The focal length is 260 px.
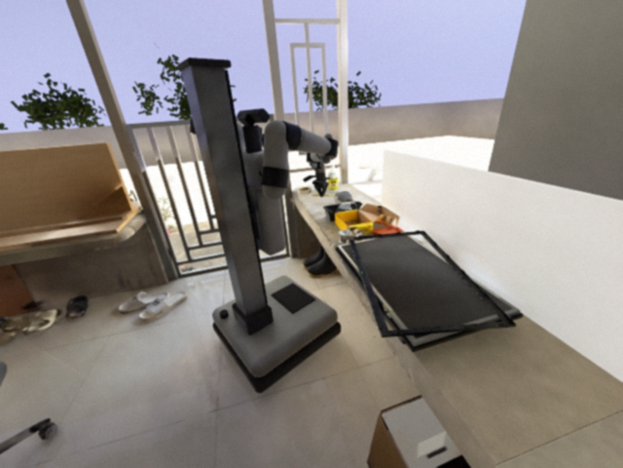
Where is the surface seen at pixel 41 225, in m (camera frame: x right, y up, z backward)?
(-1.490, 0.046, -1.426)

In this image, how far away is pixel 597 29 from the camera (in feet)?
1.760

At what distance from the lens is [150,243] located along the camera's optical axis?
1.735 metres

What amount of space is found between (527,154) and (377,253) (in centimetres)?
49.8

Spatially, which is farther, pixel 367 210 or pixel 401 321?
pixel 367 210

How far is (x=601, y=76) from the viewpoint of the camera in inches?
21.35

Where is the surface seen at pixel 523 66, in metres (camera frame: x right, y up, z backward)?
(0.558, 0.440, -0.682)

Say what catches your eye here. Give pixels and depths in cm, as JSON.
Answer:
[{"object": "open cardboard box", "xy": [368, 212], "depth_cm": 131.0}, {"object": "beige shoe", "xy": [12, 330], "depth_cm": 150.8}, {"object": "monitor panel", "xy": [400, 263], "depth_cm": 82.9}, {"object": "metal gate", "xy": [170, 132], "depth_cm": 155.3}, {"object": "office chair", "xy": [47, 429], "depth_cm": 97.3}, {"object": "wooden furniture", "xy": [40, 201], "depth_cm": 138.0}]

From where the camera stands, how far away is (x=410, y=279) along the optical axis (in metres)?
0.753

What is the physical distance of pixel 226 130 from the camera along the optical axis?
84.3 cm

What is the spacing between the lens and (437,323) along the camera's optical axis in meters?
0.598

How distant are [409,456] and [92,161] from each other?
1871mm

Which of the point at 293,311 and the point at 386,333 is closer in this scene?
the point at 386,333

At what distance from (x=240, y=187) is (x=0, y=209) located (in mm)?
1429

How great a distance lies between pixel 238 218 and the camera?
38.01 inches

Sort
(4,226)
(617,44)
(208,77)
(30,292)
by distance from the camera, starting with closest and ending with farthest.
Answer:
(617,44) < (208,77) < (4,226) < (30,292)

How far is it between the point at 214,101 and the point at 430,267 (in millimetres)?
838

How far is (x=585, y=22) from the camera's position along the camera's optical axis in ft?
1.810
